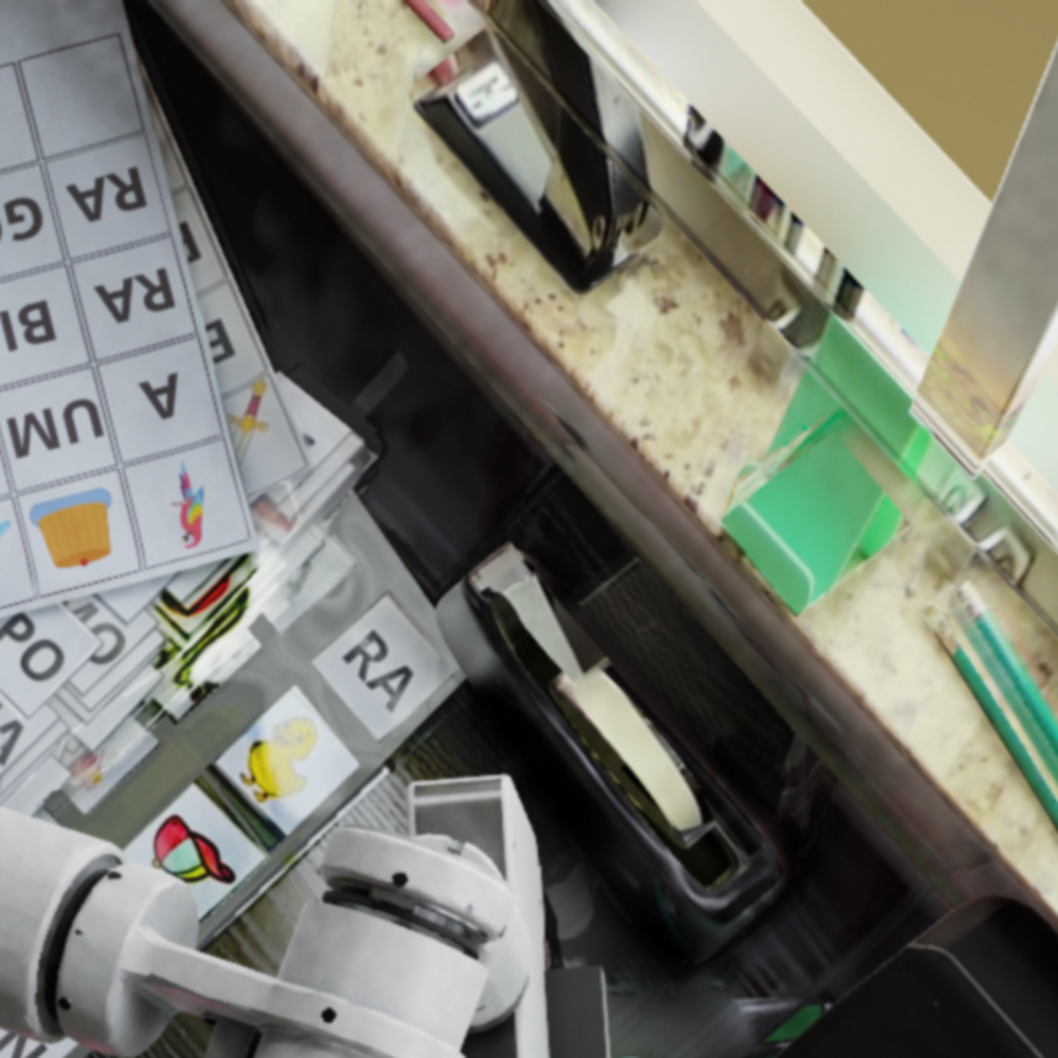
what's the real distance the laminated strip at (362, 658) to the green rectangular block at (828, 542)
Around 0.30 meters.
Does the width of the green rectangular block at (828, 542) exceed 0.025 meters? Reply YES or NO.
YES.
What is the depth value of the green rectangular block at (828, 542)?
The green rectangular block at (828, 542) sits about 1.60 meters away.
